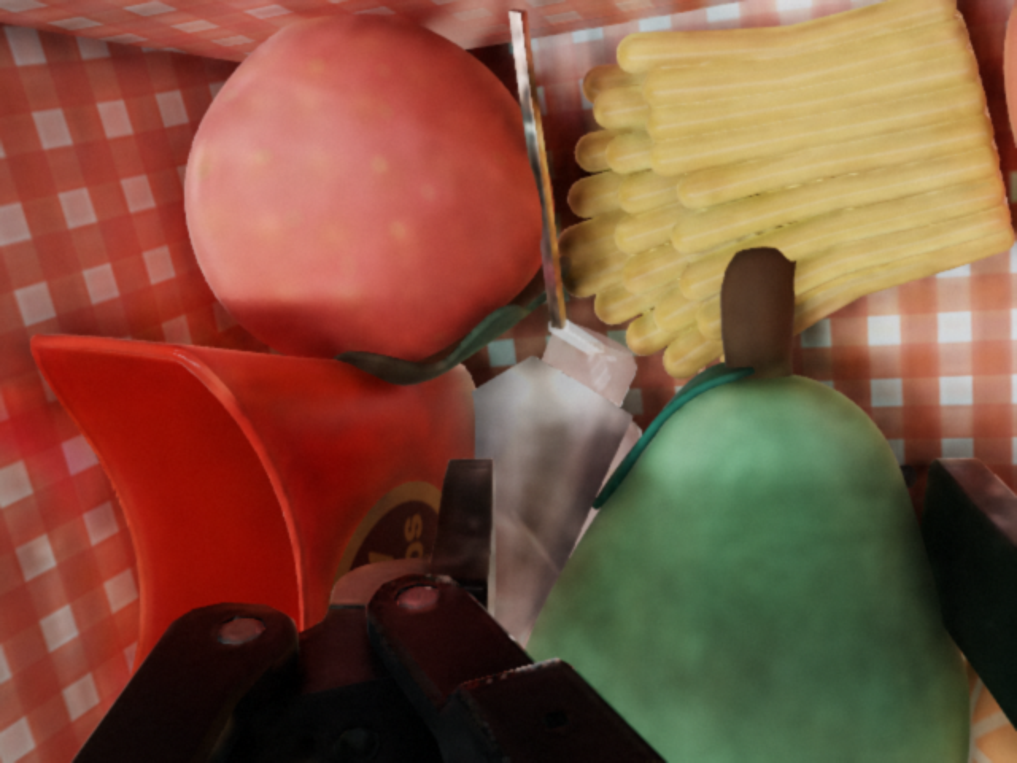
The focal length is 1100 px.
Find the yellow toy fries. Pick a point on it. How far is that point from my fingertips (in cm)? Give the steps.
Where the fingertips would meet: at (702, 500), depth ≈ 17.2 cm
Yellow toy fries: at (871, 120), depth ≈ 15.1 cm
Ahead = object depth − fingertip depth = 15.1 − 17.2 = -2.1 cm
Right of the fingertips ≈ 2.0 cm
Down from the fingertips ≈ -5.4 cm
Straight-line distance = √(ahead² + right² + down²) = √((-2.1)² + 2.0² + (-5.4)²) = 6.1 cm
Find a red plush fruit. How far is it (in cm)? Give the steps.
Location: (320, 135)
Edges: (324, 16), (398, 384)
Size in the image = √((398 − 324)² + (384 − 16)²) = 375 px
True size ≈ 5.1 cm
Distance = focal length × true size / size in the image = 1100 × 5.1 / 375 = 15.0 cm
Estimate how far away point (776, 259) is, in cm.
15.9
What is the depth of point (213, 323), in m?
0.170
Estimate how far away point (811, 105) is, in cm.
15.3
